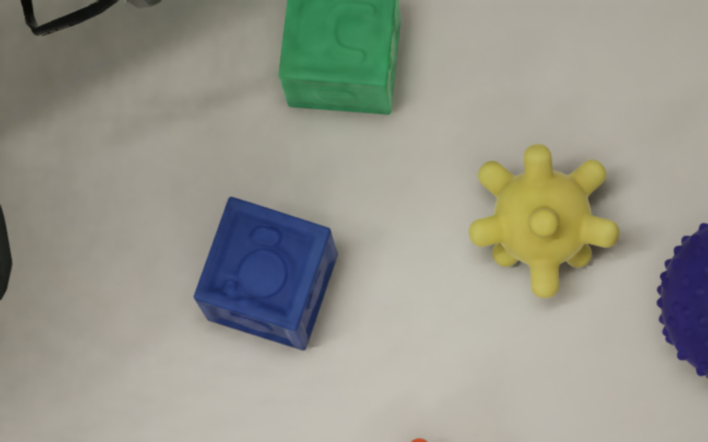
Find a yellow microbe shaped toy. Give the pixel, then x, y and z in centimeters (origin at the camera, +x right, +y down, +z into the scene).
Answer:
[551,233], at (9.5, 0.6, 112.2)

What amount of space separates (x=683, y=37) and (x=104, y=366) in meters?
0.342

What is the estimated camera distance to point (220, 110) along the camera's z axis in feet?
3.991

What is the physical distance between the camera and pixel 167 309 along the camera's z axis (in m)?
1.193

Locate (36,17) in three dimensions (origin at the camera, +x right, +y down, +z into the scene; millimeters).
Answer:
(-167, -108, 1235)

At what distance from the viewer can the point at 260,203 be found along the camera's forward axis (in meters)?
1.204

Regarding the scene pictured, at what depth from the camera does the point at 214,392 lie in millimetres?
1182

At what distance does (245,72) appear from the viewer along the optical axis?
1221 millimetres

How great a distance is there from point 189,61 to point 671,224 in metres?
0.264

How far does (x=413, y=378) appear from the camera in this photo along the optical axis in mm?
1177

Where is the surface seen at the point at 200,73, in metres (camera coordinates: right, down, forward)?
(-0.080, -0.077, 1.222)

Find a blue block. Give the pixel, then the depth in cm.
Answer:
(277,269), 114.0 cm

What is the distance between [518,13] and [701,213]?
0.464 ft

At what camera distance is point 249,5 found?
1.229 meters

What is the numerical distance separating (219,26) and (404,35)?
3.81 inches

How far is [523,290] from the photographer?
3.886 ft
